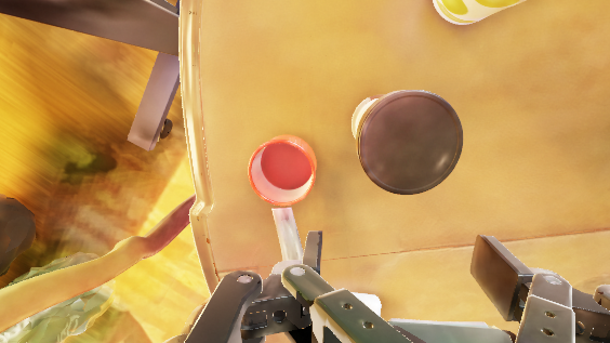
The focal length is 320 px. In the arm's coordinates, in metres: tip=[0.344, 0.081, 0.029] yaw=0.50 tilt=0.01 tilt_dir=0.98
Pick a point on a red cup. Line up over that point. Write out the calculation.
Red cup: pixel (282, 161)
Going straight down, the gripper lands at: (370, 183)
Error right in the picture ~ -0.076 m
Error up in the picture ~ 0.018 m
Picture right, in the arm's axes = (cos(yaw), sin(yaw)) = (cos(0.50), sin(0.50)) = (0.878, 0.479)
Picture up, in the arm's axes = (-sin(yaw), cos(yaw)) = (-0.479, 0.878)
Move = error right * picture right + error up * picture up = -0.076 * (0.878, 0.479) + 0.018 * (-0.479, 0.878) = (-0.075, -0.021) m
Goal = tip + move = (0.344, 0.081) + (-0.075, -0.021) = (0.269, 0.060) m
Length of the move = sqrt((-0.075)**2 + (-0.021)**2) = 0.078 m
Lined up to begin with (within 0.02 m)? 0.078 >= 0.02, so no
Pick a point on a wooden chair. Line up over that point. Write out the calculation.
Wooden chair: pixel (92, 275)
Going straight down, the gripper lands at: (370, 183)
Error right in the picture ~ -0.281 m
Error up in the picture ~ -0.110 m
Picture right, in the arm's axes = (cos(yaw), sin(yaw)) = (cos(0.50), sin(0.50)) = (0.878, 0.479)
Picture up, in the arm's axes = (-sin(yaw), cos(yaw)) = (-0.479, 0.878)
Move = error right * picture right + error up * picture up = -0.281 * (0.878, 0.479) + (-0.110) * (-0.479, 0.878) = (-0.194, -0.231) m
Goal = tip + move = (0.344, 0.081) + (-0.194, -0.231) = (0.150, -0.150) m
Length of the move = sqrt((-0.194)**2 + (-0.231)**2) = 0.302 m
Lined up to begin with (within 0.02 m)? 0.302 >= 0.02, so no
